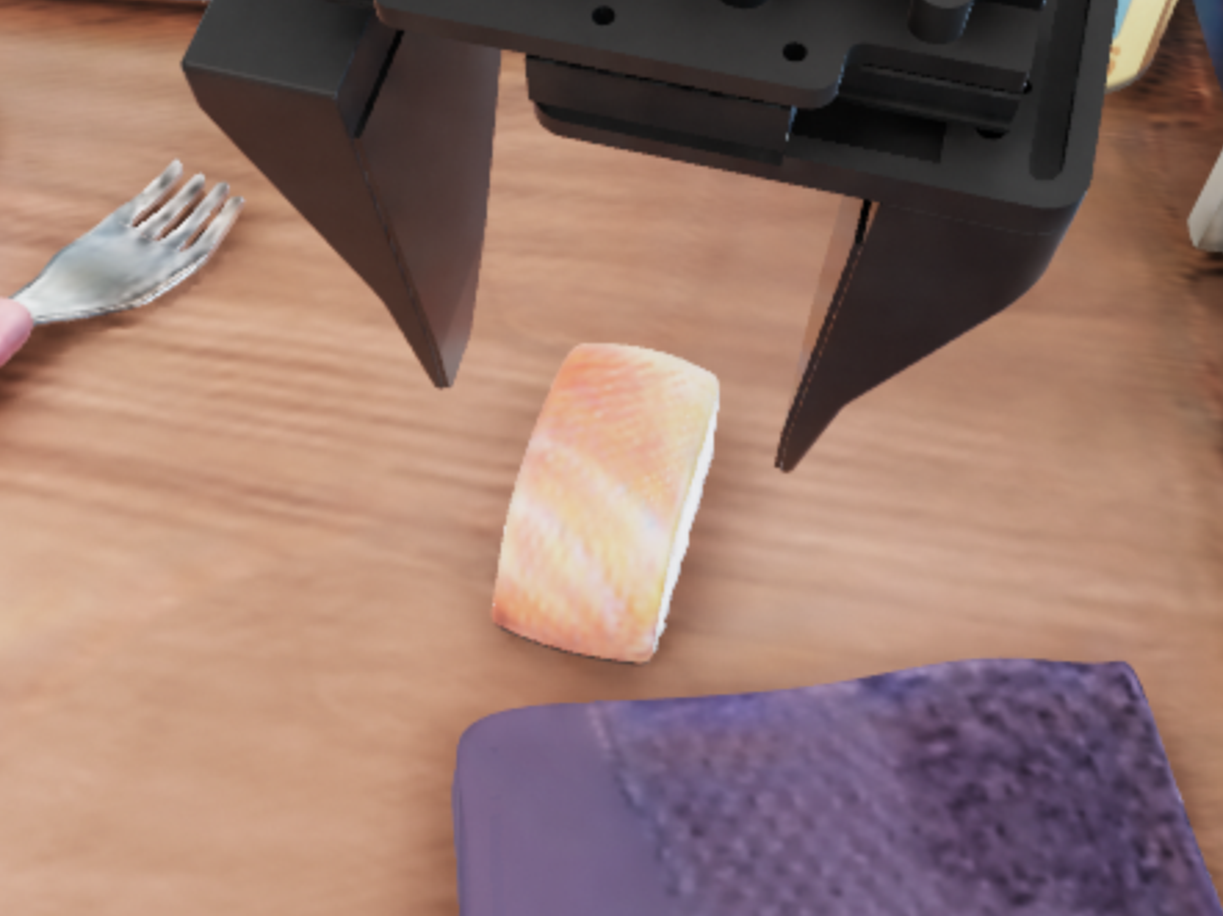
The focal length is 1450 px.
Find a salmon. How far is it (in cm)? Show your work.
Location: (640, 466)
Opposite edges: (564, 652), (646, 348)
Apparent span = sqrt((646 - 564)**2 + (652 - 348)**2) = 315 px
Actual span ~ 5.3 cm
Distance from the camera = focal length * actual span / apparent span = 1450 * 5.3 / 315 = 24.4 cm
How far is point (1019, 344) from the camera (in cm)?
29.4
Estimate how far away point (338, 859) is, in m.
0.213
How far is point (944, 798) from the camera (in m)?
0.208
